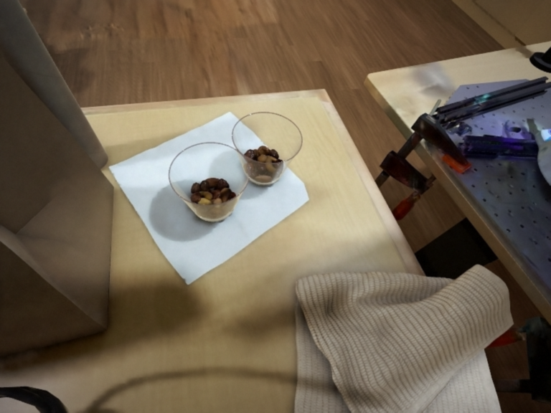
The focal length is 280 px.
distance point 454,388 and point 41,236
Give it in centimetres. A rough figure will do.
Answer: 44 centimetres
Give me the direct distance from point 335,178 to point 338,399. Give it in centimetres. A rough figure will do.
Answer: 27 centimetres
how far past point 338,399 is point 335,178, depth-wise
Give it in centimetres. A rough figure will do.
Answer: 15 centimetres
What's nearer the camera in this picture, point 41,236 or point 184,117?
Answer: point 41,236
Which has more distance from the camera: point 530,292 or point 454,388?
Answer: point 530,292
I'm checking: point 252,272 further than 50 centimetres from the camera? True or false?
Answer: false
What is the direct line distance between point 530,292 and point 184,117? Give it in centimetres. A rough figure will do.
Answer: 54 centimetres
